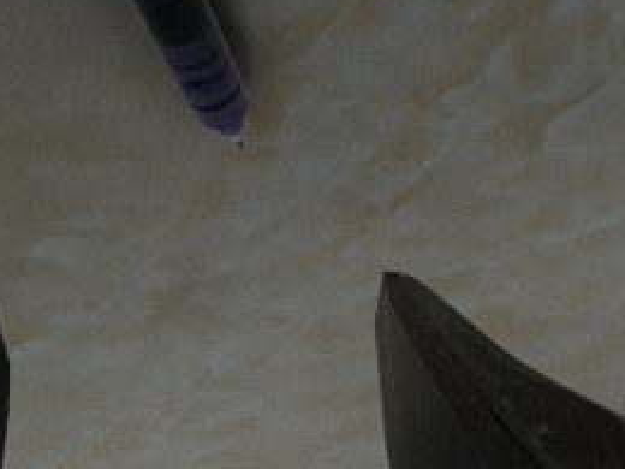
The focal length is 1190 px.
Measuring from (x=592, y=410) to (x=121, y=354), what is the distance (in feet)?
0.729

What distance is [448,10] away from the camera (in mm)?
194

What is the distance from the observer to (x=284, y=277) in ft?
0.919

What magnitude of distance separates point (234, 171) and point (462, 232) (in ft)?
0.220

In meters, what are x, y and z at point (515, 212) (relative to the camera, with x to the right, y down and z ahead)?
(0.046, -0.005, 0.269)

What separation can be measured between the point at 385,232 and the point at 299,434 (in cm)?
15.1

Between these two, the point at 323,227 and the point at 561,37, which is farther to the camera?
the point at 323,227

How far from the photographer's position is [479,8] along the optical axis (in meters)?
0.194

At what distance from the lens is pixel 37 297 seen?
0.875 feet

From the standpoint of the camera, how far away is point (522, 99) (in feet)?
0.734

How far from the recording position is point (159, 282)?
0.271 meters

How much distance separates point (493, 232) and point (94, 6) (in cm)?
13.0

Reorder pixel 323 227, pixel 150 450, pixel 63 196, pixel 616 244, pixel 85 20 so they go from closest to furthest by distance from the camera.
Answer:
pixel 85 20, pixel 63 196, pixel 323 227, pixel 616 244, pixel 150 450

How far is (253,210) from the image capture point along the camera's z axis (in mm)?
246

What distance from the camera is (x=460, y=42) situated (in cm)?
20.2

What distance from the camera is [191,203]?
0.783ft

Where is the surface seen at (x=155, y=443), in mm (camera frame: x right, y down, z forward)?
(-51, 67, 383)

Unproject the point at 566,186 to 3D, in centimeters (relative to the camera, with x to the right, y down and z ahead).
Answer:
(5.5, -1.1, 26.1)

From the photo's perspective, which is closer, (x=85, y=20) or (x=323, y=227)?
(x=85, y=20)

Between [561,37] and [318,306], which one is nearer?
[561,37]

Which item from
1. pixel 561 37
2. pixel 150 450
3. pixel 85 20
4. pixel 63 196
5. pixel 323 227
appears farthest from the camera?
pixel 150 450

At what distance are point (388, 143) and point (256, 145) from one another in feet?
0.087
